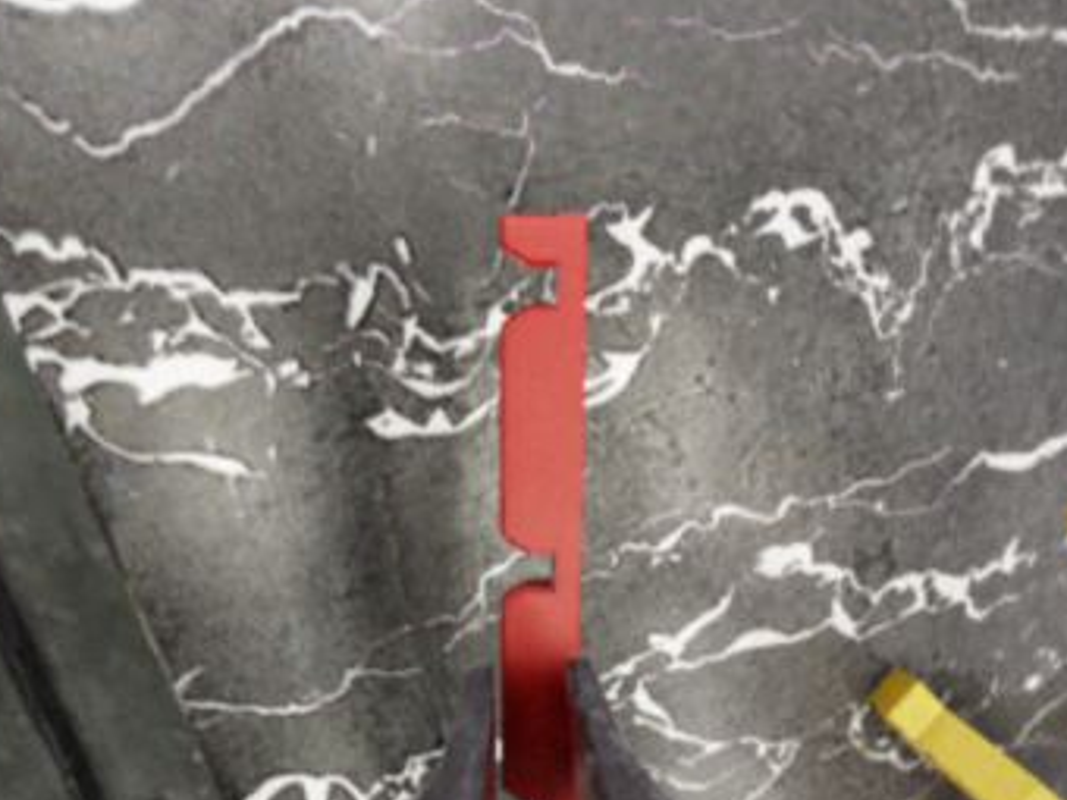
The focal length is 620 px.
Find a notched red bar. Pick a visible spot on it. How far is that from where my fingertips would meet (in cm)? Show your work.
Where the fingertips would meet: pixel (537, 727), depth: about 12.6 cm
Notched red bar: pixel (541, 368), depth: about 10.9 cm
Forward = object depth - fingertip depth = 10.9 - 12.6 = -1.7 cm
Right of the fingertips: about 0.0 cm
Down from the fingertips: about -7.1 cm
Total distance = sqrt(forward^2 + right^2 + down^2) = sqrt((-1.7)^2 + 0.0^2 + (-7.1)^2) = 7.3 cm
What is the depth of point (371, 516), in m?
0.17
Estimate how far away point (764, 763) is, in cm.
21.7
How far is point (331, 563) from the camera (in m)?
0.17
